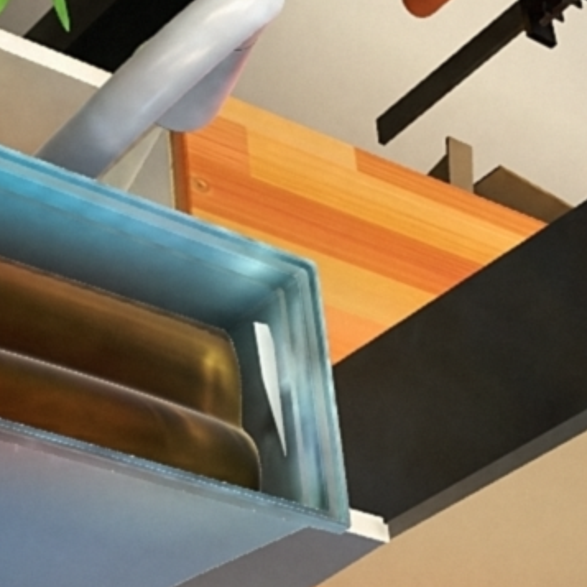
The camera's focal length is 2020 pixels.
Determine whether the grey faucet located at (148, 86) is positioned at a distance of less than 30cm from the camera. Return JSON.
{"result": false}
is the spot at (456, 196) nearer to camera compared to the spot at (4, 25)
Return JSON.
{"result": true}
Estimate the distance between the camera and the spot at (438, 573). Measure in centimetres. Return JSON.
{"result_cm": 83.7}
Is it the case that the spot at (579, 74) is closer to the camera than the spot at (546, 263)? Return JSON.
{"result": false}
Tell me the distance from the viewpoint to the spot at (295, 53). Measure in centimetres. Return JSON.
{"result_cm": 201.3}
